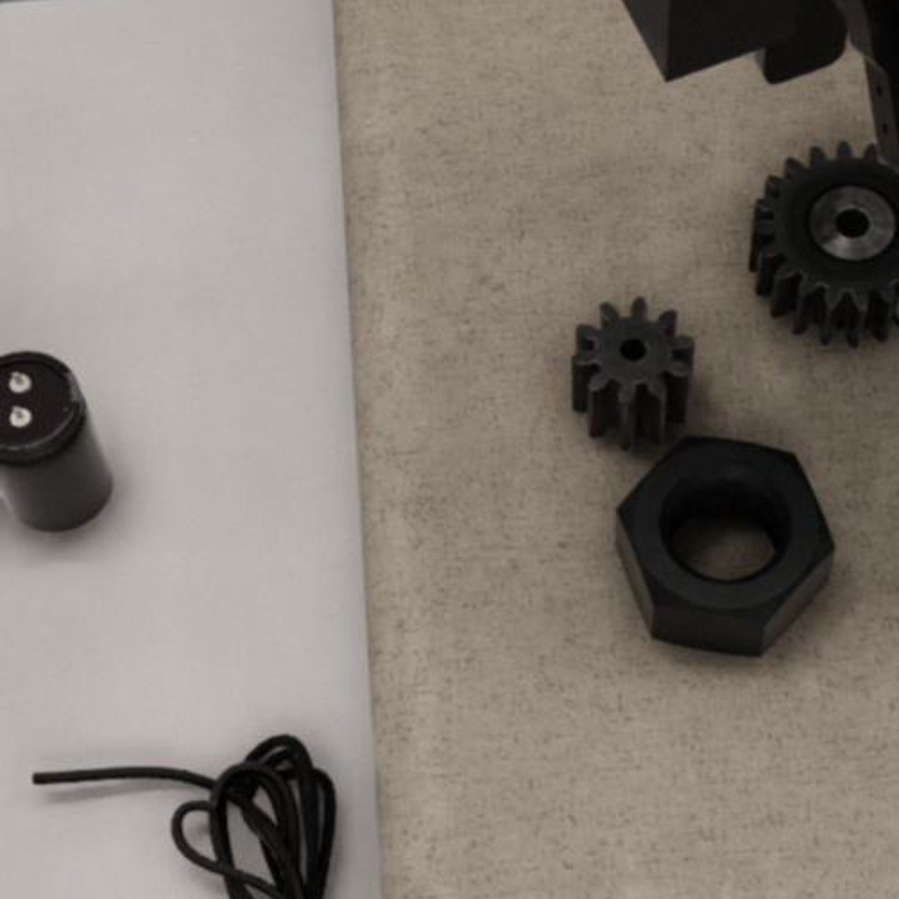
distance from camera to the black nut at <640, 530>? [metres] Answer in JSON.
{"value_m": 0.533}
How wide is the black nut at <640, 530> from the gripper's point of view? [metres] Answer in JSON.
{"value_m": 0.051}
Distance of the small gear at <627, 351> from the lens? [metres] Answer in JSON.
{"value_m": 0.561}
